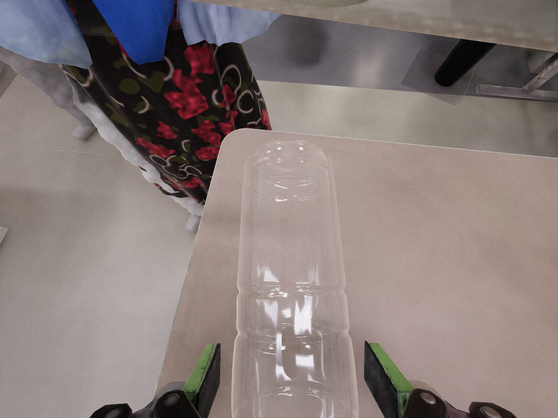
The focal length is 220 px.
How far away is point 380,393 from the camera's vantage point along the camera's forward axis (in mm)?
106

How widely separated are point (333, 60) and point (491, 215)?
166.9 cm

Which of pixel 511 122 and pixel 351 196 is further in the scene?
pixel 511 122

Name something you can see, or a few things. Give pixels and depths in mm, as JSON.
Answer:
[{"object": "large clear plastic bottle", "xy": [273, 344], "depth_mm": 109}]

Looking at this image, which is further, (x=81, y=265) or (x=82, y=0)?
(x=81, y=265)

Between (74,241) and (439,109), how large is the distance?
7.079ft

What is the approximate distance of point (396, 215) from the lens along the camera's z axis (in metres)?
0.204

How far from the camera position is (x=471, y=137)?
127.1 cm

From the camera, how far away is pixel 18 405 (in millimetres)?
851

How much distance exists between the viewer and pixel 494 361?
164 mm

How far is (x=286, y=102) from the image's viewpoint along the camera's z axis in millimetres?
1375

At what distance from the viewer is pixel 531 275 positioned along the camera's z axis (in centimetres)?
18.5

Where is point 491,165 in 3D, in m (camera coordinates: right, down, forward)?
(0.217, -0.045, 0.222)

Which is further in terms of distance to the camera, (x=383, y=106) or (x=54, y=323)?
(x=383, y=106)

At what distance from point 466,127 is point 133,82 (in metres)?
1.669

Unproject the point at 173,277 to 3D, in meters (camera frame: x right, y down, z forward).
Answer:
(-0.492, 0.317, 1.014)

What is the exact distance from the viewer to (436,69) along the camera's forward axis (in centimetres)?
142.9

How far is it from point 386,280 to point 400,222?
0.179ft
